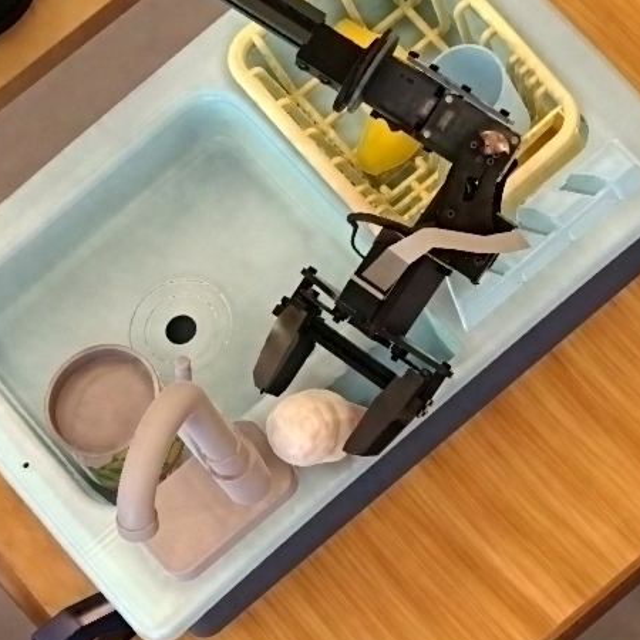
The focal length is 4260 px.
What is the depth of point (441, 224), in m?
2.21
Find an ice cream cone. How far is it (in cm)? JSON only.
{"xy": [313, 427], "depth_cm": 222.5}
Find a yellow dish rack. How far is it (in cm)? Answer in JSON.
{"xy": [559, 128], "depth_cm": 233.8}
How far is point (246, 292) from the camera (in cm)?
238.5
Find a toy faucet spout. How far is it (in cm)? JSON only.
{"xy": [131, 511], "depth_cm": 212.0}
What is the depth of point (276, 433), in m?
2.23
